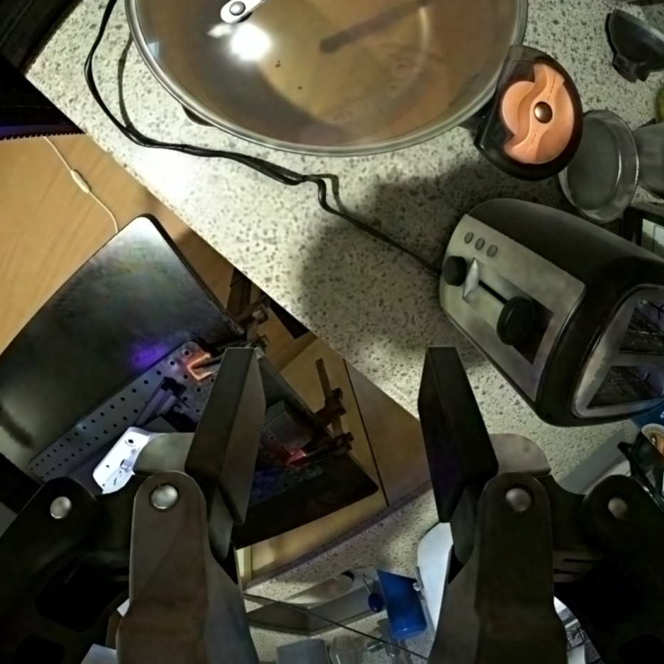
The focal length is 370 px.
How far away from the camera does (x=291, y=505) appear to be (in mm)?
622

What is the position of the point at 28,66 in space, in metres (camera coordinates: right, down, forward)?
(-0.292, -0.248, 0.203)

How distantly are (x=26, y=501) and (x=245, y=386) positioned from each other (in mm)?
739

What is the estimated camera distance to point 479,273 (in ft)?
1.00

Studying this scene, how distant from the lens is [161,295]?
0.40 meters

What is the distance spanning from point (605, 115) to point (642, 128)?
0.08m

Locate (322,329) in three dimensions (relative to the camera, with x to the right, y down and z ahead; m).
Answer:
(-0.010, -0.003, 0.384)

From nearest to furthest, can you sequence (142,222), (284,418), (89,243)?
1. (142,222)
2. (284,418)
3. (89,243)

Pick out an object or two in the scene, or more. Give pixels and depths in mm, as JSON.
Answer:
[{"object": "toaster", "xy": [526, 315], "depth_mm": 231}, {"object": "black power cord", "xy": [242, 159], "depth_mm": 283}, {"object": "shallow dish", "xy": [599, 183], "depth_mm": 338}, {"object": "cooking pot", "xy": [534, 91], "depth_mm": 155}]

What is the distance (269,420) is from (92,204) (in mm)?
1057

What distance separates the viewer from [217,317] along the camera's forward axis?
0.43 m

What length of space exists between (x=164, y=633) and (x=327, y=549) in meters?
0.72

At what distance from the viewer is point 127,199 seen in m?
1.04

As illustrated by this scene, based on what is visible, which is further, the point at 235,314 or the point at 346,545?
the point at 235,314

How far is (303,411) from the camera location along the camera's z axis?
51.5 cm

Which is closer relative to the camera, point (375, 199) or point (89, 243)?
point (375, 199)

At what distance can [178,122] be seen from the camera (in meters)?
0.27

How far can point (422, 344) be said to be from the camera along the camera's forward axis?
1.351 ft
